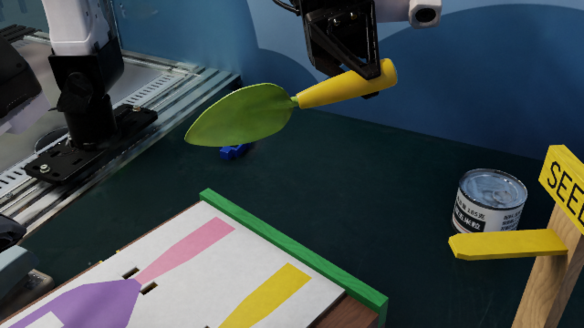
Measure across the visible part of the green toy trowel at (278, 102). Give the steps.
True size ~ 20.5 cm
Opposite edges: (184, 138), (391, 61)
Size in the image = sqrt((391 - 184)**2 + (138 - 61)**2) = 221 px
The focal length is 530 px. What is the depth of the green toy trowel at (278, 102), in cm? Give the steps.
Depth = focal length * true size / size in the image = 530 * 20.5 / 221 = 49.2 cm
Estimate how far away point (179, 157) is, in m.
0.76
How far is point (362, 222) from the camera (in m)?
0.64
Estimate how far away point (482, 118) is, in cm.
81.5
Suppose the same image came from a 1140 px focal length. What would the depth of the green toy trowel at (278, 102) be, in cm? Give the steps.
Depth = focal length * true size / size in the image = 1140 * 20.5 / 221 = 105.7 cm
